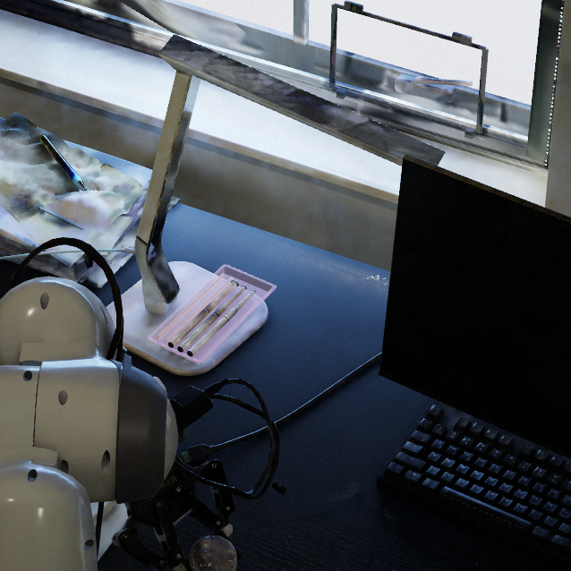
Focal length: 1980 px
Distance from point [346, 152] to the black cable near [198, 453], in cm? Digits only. 59
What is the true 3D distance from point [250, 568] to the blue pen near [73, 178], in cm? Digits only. 69
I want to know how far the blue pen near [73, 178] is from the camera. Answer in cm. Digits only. 270
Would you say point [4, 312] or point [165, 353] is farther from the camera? point [165, 353]
